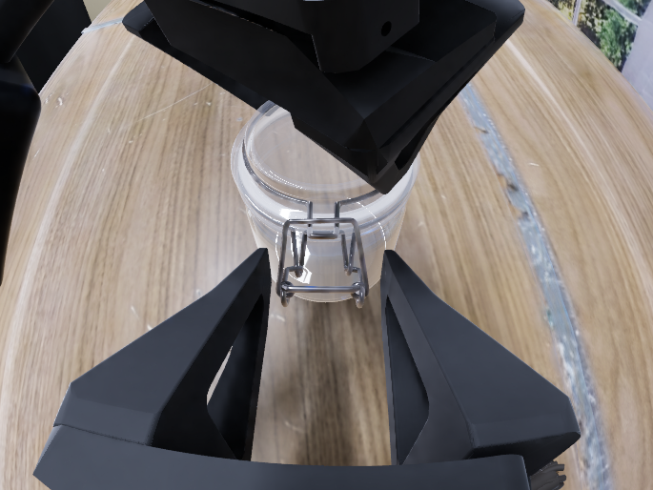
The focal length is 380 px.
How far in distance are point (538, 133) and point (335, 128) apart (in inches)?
11.45

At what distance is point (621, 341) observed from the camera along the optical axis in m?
0.185

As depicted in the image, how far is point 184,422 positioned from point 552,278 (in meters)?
0.228

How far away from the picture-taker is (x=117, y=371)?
0.053m

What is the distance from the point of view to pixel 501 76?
0.321 m

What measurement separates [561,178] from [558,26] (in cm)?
33.8

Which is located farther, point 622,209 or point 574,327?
point 622,209

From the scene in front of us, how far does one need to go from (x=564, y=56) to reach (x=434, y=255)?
1.167 feet

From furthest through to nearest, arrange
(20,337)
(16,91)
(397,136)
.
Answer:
(20,337), (397,136), (16,91)

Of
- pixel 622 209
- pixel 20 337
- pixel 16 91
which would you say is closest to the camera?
pixel 16 91

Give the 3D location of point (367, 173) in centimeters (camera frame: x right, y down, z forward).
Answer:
(0.8, -1.3, 6.9)

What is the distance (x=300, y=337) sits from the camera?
7.67 inches

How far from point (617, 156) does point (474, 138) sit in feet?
0.500

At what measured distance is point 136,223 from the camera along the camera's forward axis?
0.234 m

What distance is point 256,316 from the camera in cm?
10.7

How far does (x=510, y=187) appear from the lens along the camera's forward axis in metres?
0.247

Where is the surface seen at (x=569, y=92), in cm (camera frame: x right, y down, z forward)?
(25.4, -15.9, 31.5)

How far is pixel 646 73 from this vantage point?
0.311m

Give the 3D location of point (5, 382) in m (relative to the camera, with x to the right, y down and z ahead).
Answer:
(-0.211, 0.090, 0.172)

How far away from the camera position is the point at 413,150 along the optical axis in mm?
123

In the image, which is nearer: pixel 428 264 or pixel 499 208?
pixel 428 264

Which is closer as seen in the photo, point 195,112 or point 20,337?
point 20,337

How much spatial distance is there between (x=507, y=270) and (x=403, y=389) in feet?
0.490
